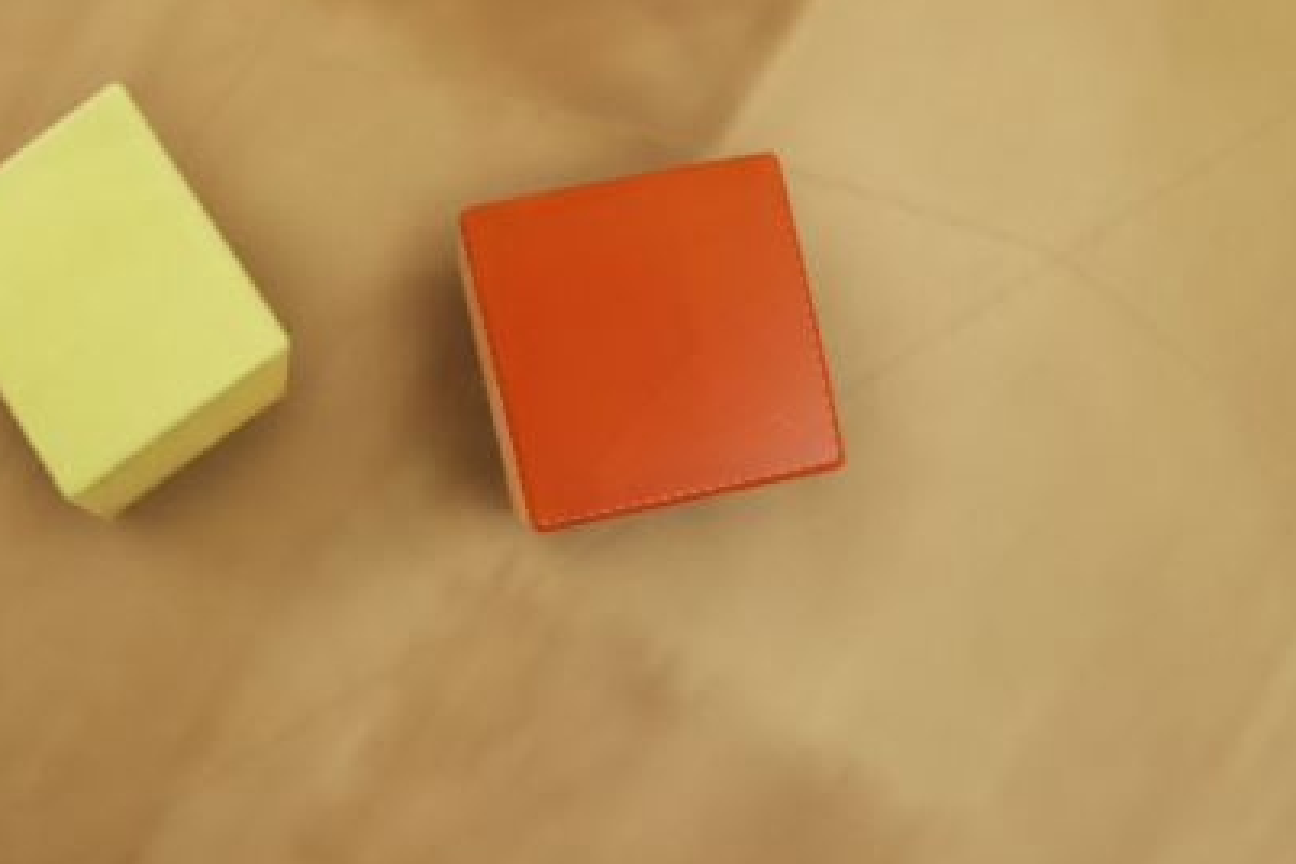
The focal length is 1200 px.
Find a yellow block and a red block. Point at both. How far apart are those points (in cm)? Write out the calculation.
Yellow block: at (69, 265), depth ≈ 11.3 cm
Red block: at (598, 401), depth ≈ 11.4 cm
Offset in the image plane ≈ 5.4 cm
Depth offset = 11.4 - 11.3 = 0.1 cm
Total distance = √(offset in the image plane² + depth offset²) = √(5.4² + 0.1²) = 5.4 cm
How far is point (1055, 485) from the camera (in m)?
0.144
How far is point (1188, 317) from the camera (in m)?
0.142
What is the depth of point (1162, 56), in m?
0.140
